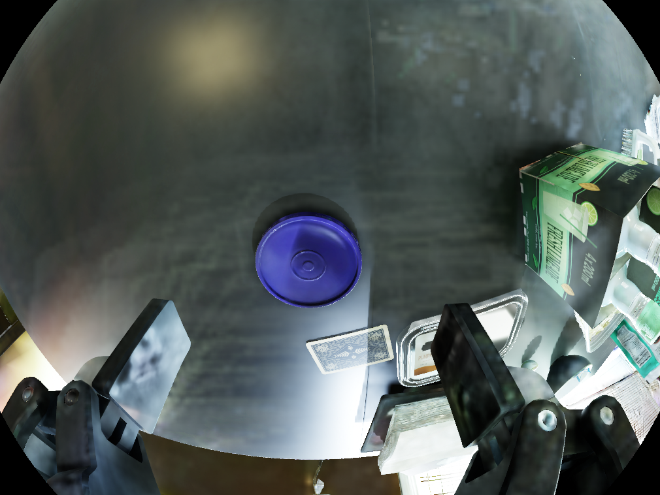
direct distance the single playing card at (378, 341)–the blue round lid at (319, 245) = 5.2 in
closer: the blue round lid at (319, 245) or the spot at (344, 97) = the spot at (344, 97)
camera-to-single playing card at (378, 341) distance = 10.2 in
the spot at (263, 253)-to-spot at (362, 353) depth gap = 2.6 in
